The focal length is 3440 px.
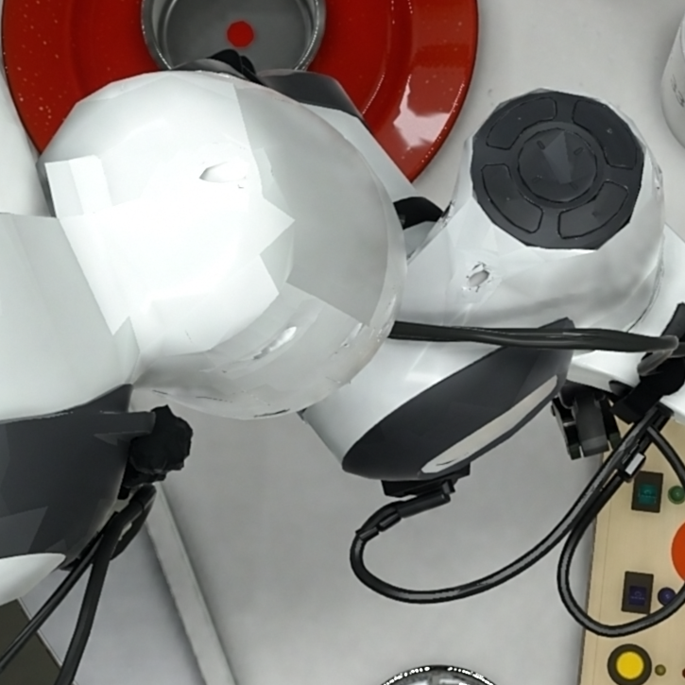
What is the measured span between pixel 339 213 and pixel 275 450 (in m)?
0.72

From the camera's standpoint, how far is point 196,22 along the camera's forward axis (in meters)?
1.87

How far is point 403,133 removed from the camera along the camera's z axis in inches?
72.58

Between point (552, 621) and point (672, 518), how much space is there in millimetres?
84

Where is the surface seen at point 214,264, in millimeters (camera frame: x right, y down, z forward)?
(-40, -24, 1067)

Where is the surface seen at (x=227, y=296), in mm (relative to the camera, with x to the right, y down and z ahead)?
(-36, -14, 1071)

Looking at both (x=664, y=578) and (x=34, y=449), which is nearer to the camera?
(x=34, y=449)

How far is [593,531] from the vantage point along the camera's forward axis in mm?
1793

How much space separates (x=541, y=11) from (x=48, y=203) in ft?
2.72

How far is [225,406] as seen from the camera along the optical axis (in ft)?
3.79

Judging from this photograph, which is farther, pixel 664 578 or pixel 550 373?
pixel 664 578

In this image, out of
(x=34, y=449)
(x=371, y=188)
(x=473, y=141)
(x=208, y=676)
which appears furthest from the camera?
(x=208, y=676)

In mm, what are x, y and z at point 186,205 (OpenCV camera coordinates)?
(-48, -42, 1065)

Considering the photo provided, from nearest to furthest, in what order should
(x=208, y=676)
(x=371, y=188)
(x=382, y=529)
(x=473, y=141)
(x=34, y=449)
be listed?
(x=34, y=449)
(x=371, y=188)
(x=473, y=141)
(x=382, y=529)
(x=208, y=676)

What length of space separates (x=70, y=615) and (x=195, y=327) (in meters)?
0.75

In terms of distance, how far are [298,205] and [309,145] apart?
0.03 m

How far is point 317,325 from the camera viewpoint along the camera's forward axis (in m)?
1.12

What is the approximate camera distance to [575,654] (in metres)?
1.79

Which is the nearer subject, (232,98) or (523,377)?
(232,98)

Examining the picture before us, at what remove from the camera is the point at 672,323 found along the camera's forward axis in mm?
1485

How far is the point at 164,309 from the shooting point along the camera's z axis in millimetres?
1071

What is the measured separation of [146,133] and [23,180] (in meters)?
0.04

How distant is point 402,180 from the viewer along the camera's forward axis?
142.1 cm
